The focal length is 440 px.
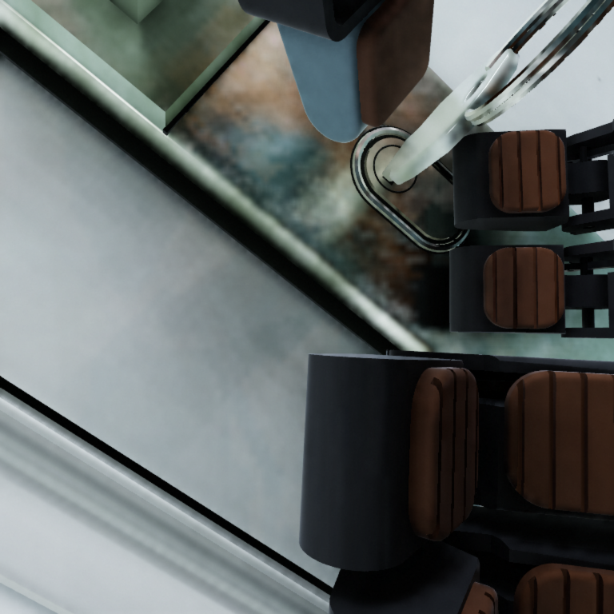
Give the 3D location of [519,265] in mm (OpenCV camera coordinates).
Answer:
(46, -9, 96)

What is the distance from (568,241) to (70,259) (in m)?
0.132

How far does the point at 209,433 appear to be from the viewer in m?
0.103

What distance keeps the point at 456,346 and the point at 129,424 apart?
0.081m

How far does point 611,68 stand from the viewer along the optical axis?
156 millimetres

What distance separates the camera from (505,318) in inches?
3.75

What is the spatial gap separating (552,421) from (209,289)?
0.076 meters

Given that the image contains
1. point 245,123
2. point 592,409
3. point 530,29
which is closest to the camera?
point 592,409

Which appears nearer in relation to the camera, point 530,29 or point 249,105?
point 530,29

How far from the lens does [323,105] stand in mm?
81

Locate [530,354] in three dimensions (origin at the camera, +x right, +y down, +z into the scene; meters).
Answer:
(0.061, 0.013, 0.120)

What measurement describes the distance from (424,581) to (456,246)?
8.6cm

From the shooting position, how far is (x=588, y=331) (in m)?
0.098

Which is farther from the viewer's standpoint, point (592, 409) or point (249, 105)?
point (249, 105)

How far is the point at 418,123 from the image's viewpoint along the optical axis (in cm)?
11.6

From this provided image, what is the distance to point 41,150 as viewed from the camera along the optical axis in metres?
0.098

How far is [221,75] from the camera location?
100 millimetres

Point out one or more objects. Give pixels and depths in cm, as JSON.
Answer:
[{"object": "silver key", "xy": [492, 94], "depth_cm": 7.5}]
